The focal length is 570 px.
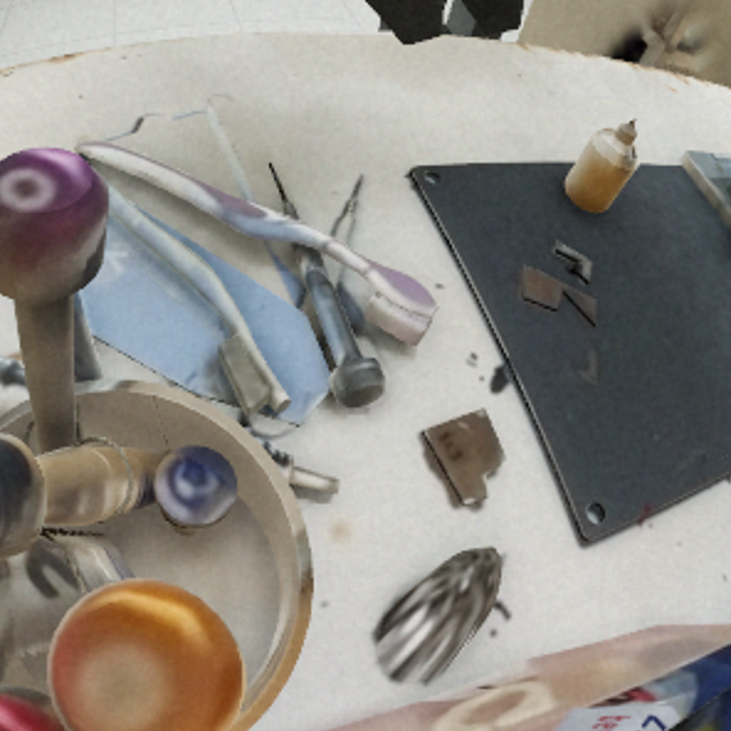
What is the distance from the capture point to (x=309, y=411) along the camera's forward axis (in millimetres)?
200

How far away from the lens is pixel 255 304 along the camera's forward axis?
216 millimetres

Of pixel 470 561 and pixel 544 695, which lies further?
pixel 470 561

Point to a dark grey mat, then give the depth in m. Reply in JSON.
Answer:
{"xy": [670, 386], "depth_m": 0.242}

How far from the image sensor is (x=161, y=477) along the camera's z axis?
0.118 m

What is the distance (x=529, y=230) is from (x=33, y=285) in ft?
0.802

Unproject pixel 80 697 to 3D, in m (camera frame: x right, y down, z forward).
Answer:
(-0.024, 0.029, 0.039)

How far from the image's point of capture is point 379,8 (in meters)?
0.150

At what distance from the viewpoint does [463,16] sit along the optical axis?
26.09 inches

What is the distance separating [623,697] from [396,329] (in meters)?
0.147

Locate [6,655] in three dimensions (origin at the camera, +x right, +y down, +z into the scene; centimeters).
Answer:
(-5.7, 4.7, 7.1)

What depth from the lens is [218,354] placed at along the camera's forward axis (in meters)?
0.197

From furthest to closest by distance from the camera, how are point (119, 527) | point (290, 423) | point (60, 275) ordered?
point (290, 423) > point (119, 527) > point (60, 275)

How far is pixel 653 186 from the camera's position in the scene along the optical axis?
0.318 metres

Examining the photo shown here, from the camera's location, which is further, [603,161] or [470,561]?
[603,161]

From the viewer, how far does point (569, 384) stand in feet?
0.750

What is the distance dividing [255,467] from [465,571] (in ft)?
0.267

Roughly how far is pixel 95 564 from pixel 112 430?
0.038 m
